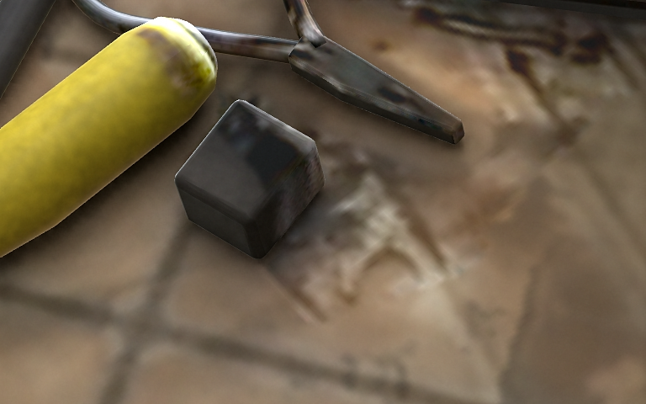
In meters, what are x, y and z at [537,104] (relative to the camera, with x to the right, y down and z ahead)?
(0.052, -0.023, 0.596)

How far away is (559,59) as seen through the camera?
602mm

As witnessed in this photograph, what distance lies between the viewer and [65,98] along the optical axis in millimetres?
582

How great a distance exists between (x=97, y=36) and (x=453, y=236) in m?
0.111

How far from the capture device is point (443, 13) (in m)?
0.615

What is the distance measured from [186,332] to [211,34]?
3.17 inches

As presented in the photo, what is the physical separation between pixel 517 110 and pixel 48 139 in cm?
11.3

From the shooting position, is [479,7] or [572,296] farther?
[479,7]

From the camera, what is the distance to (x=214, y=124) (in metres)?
0.605

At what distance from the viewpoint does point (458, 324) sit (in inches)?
22.25

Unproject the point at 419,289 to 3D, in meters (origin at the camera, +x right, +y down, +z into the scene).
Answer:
(0.022, 0.020, 0.572)

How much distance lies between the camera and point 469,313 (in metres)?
0.566

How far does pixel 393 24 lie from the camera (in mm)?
615

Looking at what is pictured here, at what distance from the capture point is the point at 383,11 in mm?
617

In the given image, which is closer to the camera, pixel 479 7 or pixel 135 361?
pixel 135 361

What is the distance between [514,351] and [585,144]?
59 mm

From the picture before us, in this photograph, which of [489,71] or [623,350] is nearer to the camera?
[623,350]

